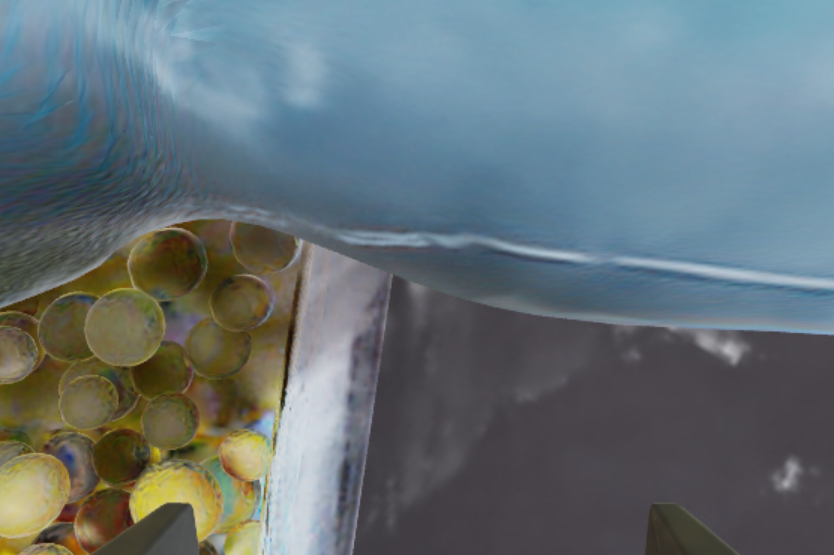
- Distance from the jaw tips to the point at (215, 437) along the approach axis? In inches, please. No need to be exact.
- 9 in
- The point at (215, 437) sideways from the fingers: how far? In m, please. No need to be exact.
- 0.10 m to the left
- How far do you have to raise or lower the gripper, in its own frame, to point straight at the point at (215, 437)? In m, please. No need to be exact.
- 0.15 m down
